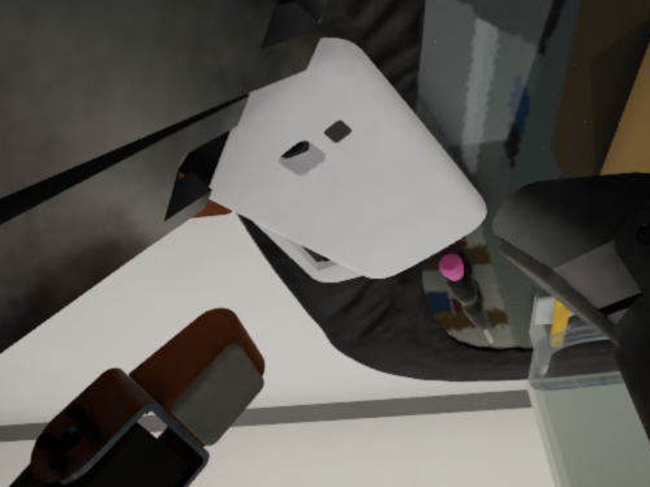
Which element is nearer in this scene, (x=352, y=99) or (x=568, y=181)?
(x=568, y=181)

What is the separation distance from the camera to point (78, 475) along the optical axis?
98mm

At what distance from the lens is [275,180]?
0.135m

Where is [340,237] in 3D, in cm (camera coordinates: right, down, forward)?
(0.6, -0.2, 17.1)

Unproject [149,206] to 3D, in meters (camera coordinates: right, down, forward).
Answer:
(-0.027, -0.006, 0.067)

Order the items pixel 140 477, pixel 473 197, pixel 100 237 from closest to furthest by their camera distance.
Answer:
1. pixel 100 237
2. pixel 140 477
3. pixel 473 197

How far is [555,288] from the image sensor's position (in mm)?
81

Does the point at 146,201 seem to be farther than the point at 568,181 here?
No

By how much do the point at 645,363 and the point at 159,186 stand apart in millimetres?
69

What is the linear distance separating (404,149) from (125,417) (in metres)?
0.108

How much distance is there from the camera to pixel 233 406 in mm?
126

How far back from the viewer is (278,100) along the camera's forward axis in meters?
0.111

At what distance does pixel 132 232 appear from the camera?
6.9cm

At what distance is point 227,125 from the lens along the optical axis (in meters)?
0.068

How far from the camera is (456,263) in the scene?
0.719ft

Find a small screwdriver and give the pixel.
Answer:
(453, 271)

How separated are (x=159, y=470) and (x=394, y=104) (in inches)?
4.64
